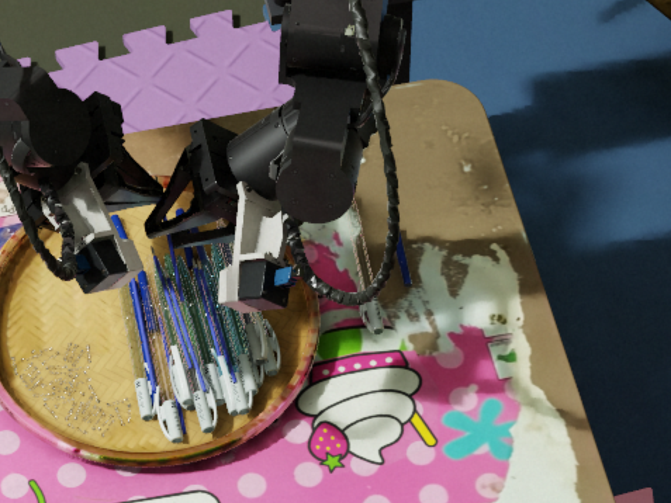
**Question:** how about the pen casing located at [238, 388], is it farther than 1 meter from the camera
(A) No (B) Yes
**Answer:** (B) Yes

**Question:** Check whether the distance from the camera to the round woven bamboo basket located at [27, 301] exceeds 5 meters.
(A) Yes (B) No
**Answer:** (B) No

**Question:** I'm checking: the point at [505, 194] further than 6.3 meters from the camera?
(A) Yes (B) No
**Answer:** (B) No

